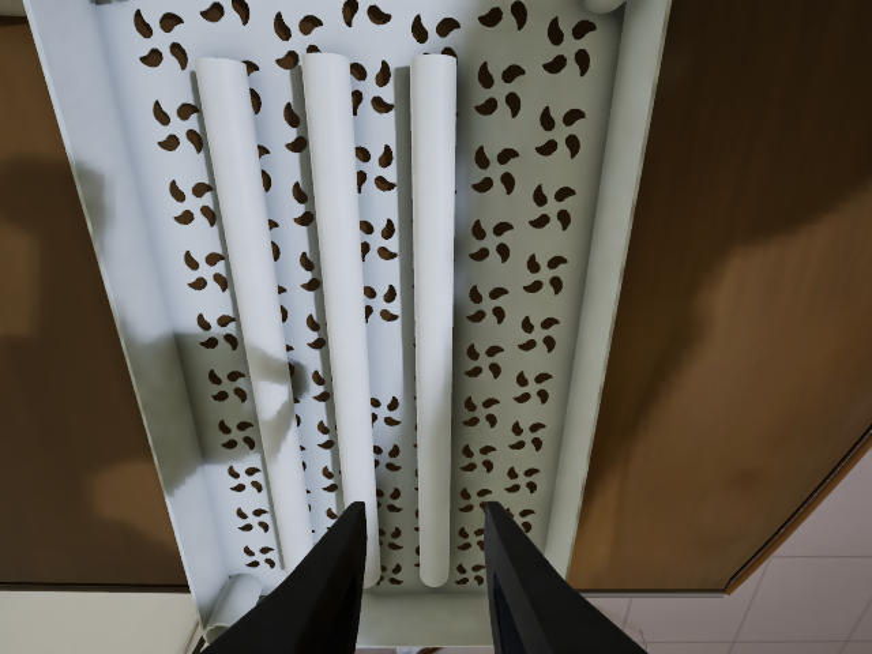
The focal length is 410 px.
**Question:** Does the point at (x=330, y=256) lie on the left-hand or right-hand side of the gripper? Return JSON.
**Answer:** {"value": "left"}

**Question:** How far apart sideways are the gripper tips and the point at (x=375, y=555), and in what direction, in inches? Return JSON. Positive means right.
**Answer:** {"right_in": -1.2}

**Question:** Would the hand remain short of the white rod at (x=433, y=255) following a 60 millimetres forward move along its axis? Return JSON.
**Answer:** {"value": true}

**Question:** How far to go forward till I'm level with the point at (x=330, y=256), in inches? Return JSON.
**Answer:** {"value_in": 3.5}

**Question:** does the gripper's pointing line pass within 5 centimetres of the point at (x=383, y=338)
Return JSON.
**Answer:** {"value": true}

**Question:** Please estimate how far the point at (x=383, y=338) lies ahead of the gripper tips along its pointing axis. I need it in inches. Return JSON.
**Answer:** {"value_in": 4.2}

